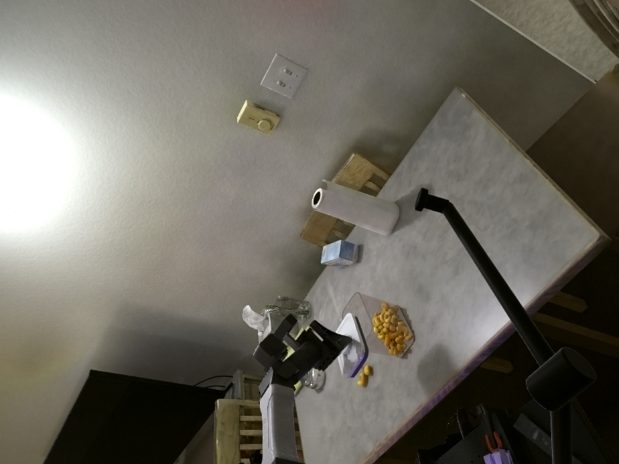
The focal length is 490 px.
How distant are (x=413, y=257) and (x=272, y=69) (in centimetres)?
73.7

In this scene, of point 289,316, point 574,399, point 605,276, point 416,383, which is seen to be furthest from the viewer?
point 605,276

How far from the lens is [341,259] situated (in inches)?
68.57

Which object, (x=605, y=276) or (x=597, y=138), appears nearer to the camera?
(x=597, y=138)

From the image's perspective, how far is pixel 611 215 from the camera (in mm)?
1288

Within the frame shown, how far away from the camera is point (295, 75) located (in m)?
1.584

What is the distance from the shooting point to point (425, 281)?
1.404 m

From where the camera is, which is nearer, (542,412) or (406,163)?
(542,412)

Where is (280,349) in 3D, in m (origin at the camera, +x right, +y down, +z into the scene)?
(-0.066, 0.268, 1.136)

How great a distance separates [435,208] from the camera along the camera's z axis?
813mm

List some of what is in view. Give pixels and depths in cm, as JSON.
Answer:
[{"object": "white paper towel roll", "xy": [341, 196], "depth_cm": 151.7}, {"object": "light blue tea box", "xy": [341, 249], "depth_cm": 173.5}, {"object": "white lid", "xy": [350, 367], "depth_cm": 122.1}]

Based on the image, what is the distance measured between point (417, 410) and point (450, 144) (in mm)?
769

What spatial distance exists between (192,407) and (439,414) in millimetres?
1189

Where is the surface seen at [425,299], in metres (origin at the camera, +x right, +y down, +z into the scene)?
(0.325, 0.190, 1.384)

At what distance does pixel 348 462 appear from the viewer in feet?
4.850

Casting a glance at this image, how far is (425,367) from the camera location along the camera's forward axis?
1.308m

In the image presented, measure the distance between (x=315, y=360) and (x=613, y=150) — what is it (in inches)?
39.06

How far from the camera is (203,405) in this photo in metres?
2.465
